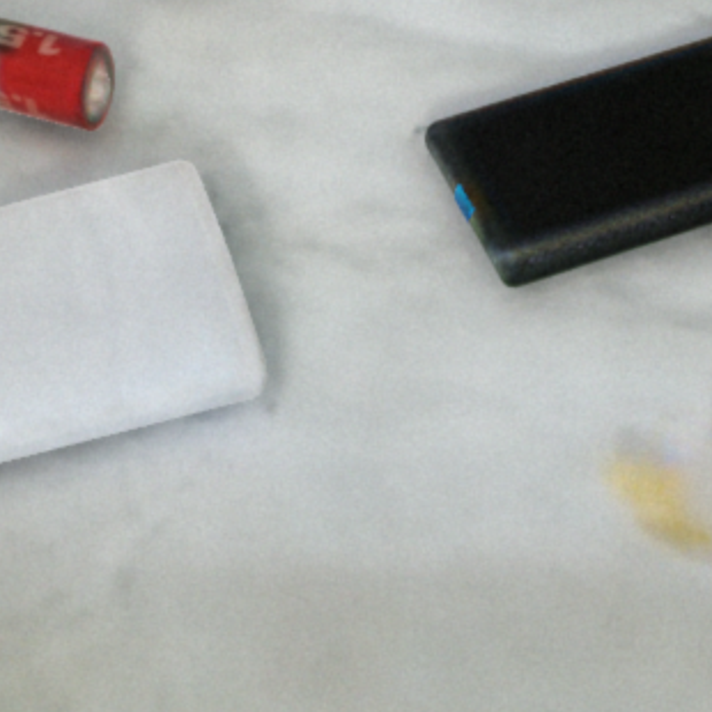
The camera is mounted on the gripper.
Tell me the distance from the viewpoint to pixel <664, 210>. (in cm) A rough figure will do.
Roughly 15 cm.
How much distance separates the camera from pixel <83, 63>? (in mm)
Roughly 153 mm.
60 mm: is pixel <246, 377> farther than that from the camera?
Yes.
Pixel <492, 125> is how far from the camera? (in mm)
Roughly 162 mm.
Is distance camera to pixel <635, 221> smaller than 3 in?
No.
